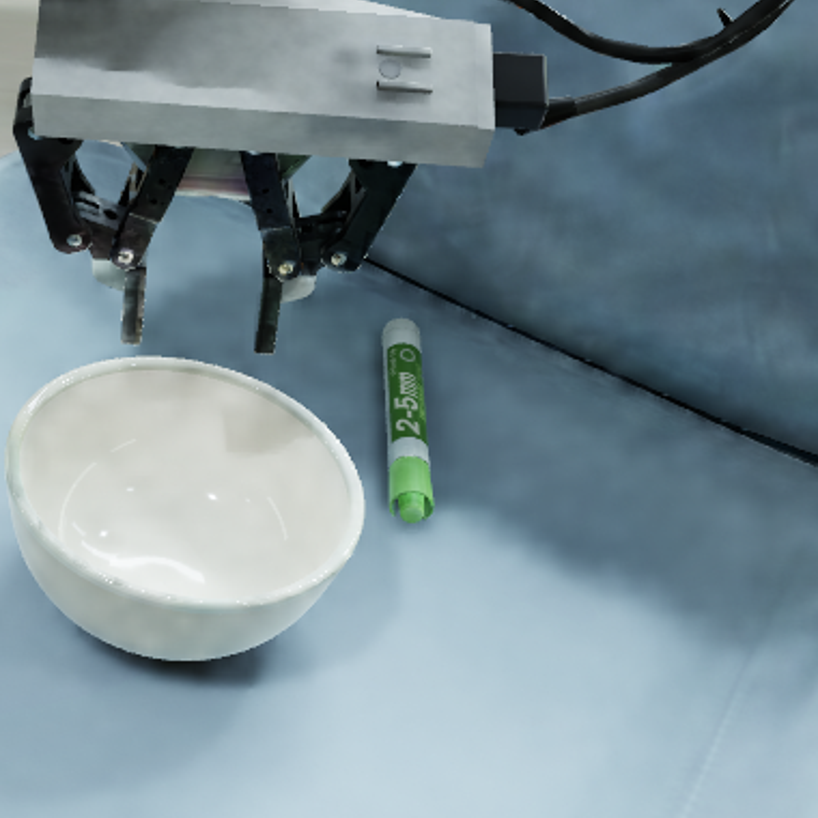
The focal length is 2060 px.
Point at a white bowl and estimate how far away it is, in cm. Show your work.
Location: (248, 511)
Edges: (11, 509), (363, 509)
Apparent size = 363 − 11 = 352 px
True size ≈ 12.8 cm
Distance = focal length × true size / apparent size = 2060 × 12.8 / 352 = 74.9 cm
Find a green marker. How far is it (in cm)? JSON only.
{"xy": [401, 379], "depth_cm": 88.0}
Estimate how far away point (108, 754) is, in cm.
70.8
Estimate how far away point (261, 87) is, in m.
0.583
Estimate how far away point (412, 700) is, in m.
0.749
